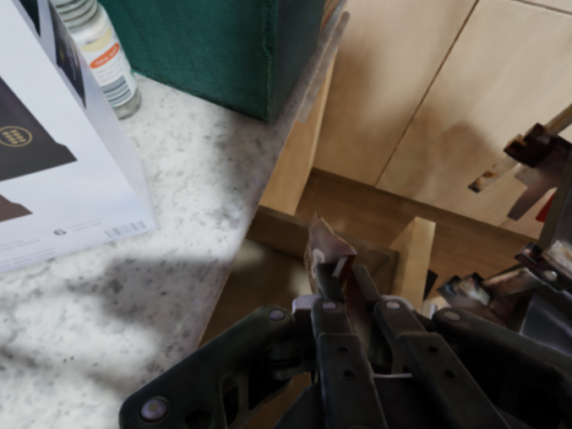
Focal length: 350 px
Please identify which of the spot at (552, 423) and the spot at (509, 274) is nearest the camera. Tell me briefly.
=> That's the spot at (552, 423).
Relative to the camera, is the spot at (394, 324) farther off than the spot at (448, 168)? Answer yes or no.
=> No.
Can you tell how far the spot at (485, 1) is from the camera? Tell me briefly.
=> 23.1 inches, roughly.
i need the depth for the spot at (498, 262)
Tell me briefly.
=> Approximately 47.0 inches.
